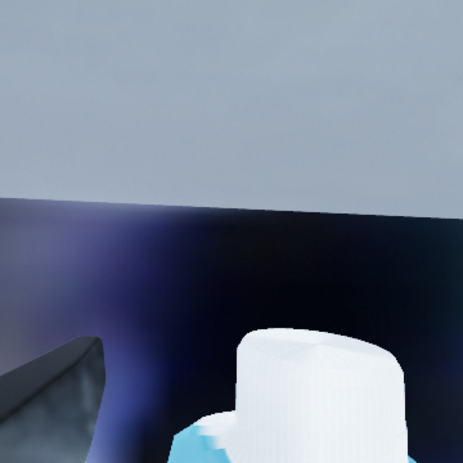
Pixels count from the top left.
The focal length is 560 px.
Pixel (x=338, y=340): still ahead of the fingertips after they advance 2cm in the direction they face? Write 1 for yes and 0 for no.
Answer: 0
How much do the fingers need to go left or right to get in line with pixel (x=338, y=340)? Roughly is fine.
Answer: right 1cm
